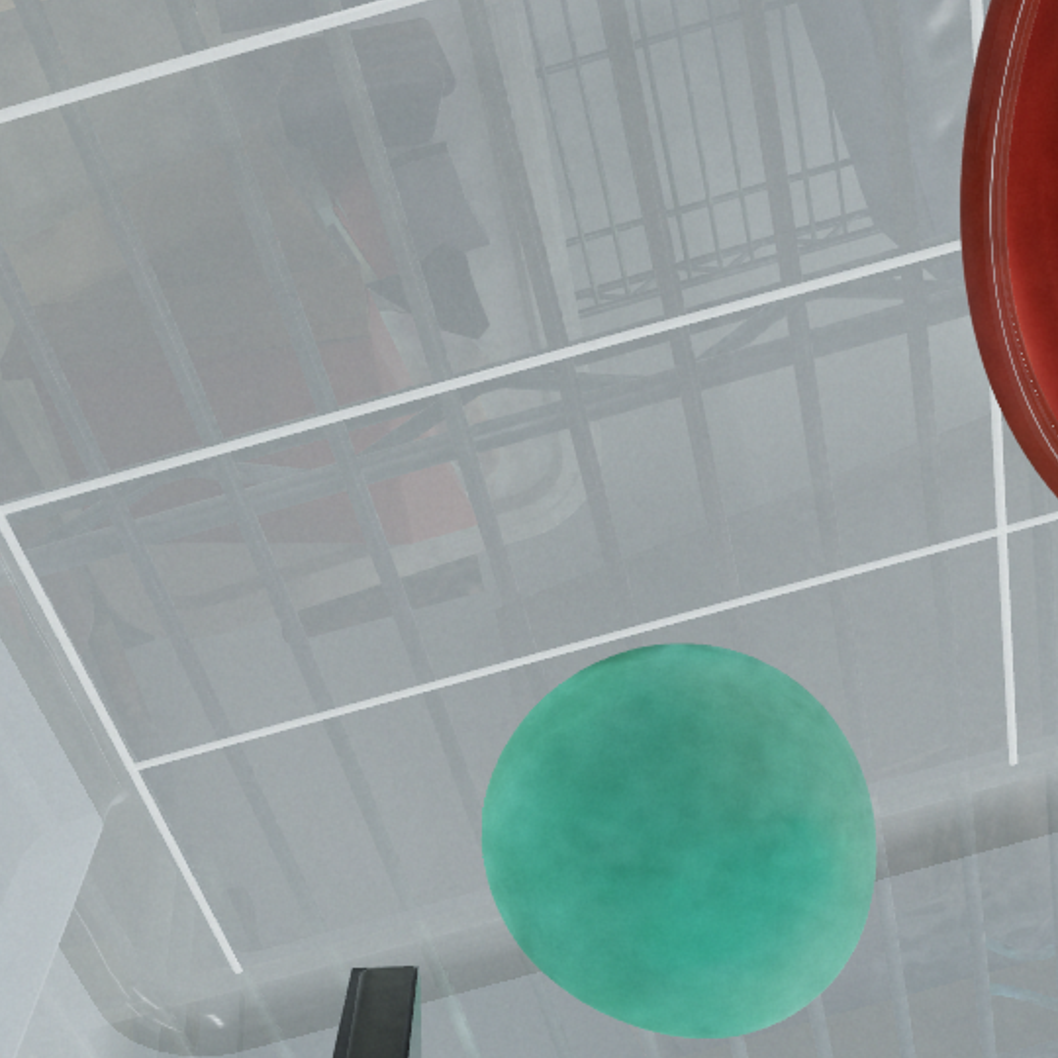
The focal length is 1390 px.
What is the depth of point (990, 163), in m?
0.161
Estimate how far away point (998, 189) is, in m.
0.163
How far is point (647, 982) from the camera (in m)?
0.220
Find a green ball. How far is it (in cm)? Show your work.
Position in the image: (739, 829)
Opposite edges: (678, 642), (678, 1036)
Apparent span = 1036 - 642 = 394 px
Actual span ~ 6.4 cm
Depth = focal length * actual span / apparent span = 1390 * 6.4 / 394 = 22.6 cm
